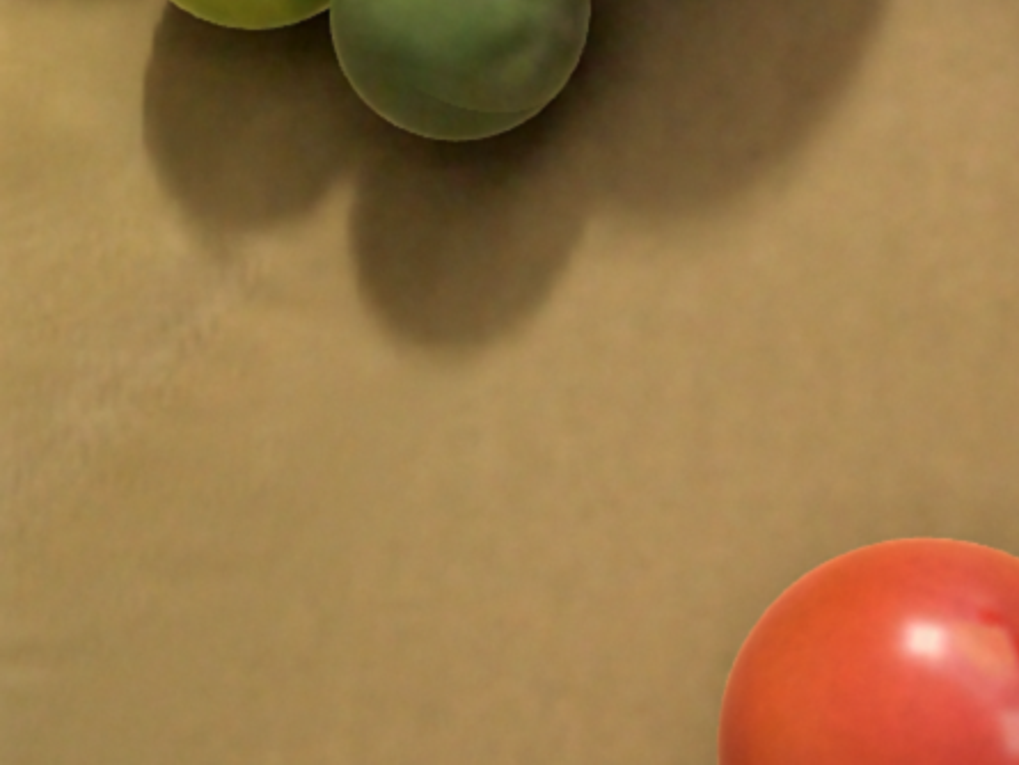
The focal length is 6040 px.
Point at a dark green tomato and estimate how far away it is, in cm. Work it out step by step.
Position in the image: (484, 42)
Edges: (329, 9), (590, 9)
Size in the image = 590 - 329 = 261 px
Actual size ≈ 3.2 cm
Distance = focal length · actual size / size in the image = 6040 · 3.2 / 261 = 74.1 cm
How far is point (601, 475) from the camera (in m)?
0.742
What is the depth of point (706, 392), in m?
0.743
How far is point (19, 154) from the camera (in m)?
0.779
